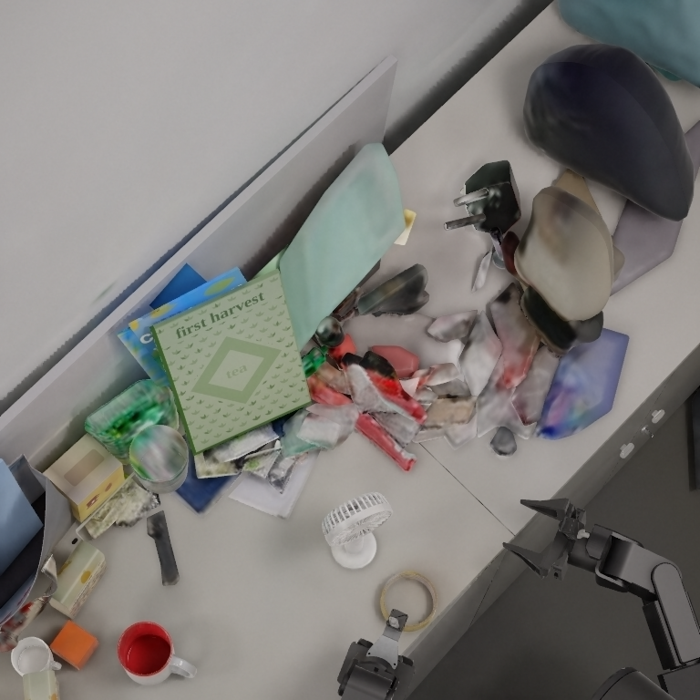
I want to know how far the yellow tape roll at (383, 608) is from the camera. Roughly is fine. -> That's 2.9 metres.
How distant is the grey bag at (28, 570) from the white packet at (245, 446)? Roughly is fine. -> Somewhere around 0.4 metres.
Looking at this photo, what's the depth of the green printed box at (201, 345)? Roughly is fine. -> Roughly 2.9 metres from the viewpoint.
